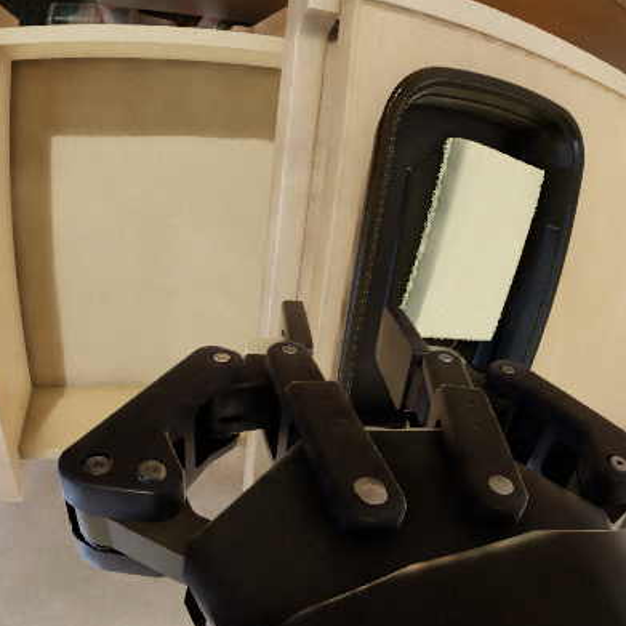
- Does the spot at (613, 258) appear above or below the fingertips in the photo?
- above
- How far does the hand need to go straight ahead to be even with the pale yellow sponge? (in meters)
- 0.089 m
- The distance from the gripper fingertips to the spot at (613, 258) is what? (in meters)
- 0.328 m
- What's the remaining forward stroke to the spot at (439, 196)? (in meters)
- 0.097 m
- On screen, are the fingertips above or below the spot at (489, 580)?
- above
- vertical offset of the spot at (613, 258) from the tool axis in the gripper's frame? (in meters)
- down by 0.019 m
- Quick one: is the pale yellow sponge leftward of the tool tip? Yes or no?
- no
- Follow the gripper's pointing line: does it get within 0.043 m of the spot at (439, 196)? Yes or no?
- no
